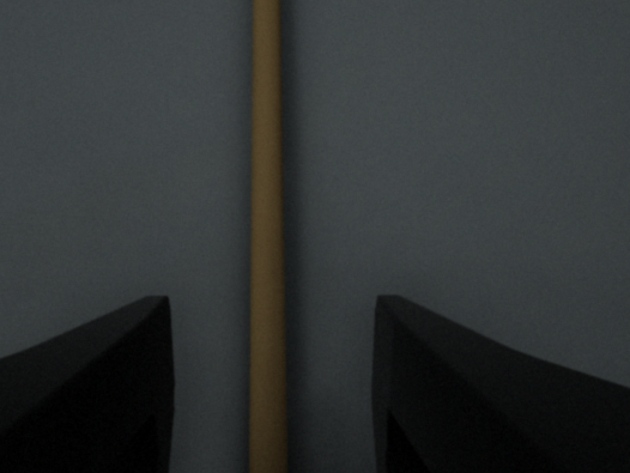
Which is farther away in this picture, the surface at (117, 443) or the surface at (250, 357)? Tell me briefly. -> Looks like the surface at (250, 357).
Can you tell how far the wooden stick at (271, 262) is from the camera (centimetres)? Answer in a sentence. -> I'd estimate 13.0 cm.
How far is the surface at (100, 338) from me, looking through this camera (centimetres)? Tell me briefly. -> Approximately 7.7 cm.
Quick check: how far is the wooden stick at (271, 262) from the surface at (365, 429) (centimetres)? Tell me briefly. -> Close to 2.5 cm.
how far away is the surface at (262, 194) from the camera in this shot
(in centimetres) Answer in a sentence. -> I'd say 13.5 cm.
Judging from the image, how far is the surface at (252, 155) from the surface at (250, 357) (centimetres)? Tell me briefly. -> approx 3.3 cm
